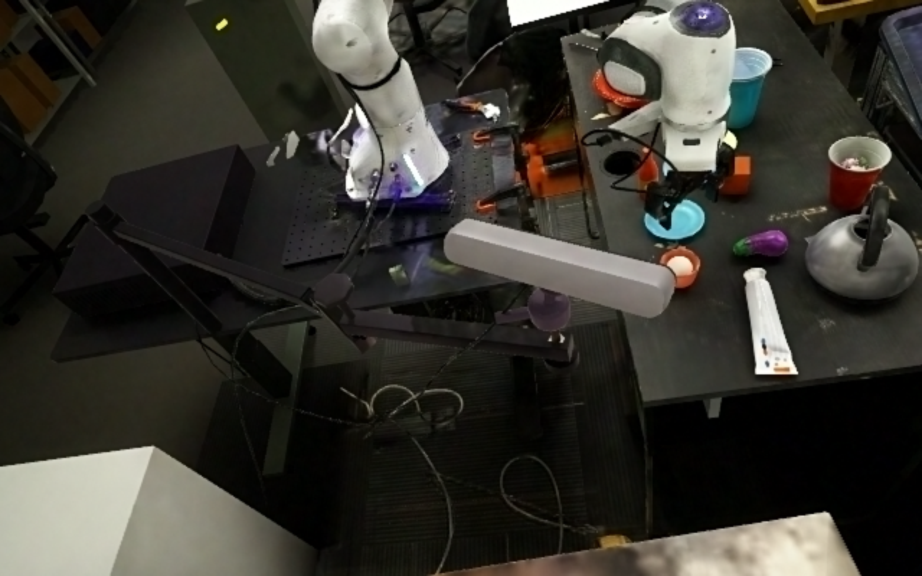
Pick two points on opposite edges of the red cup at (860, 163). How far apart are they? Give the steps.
True size ≈ 11.0 cm
Endpoints: (860, 137), (860, 207)
Apparent size = 207 - 137 = 70 px
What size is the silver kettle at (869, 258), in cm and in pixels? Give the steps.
True size ≈ 13.2 cm
Endpoints: (837, 220), (899, 295)
Apparent size = √((899 - 837)² + (295 - 220)²) = 97 px
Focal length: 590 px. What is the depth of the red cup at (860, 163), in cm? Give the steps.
Depth = focal length · true size / apparent size = 590 · 11.0 / 70 = 92.7 cm
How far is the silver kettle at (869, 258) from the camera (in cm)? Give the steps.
Depth = focal length · true size / apparent size = 590 · 13.2 / 97 = 80.3 cm
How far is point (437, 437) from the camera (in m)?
1.75
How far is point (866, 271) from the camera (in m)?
0.82
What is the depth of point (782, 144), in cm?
109.3
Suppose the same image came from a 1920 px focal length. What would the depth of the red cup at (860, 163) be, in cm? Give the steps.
Depth = focal length · true size / apparent size = 1920 · 11.0 / 70 = 301.7 cm
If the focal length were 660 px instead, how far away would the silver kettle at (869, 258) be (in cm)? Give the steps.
Depth = focal length · true size / apparent size = 660 · 13.2 / 97 = 89.8 cm
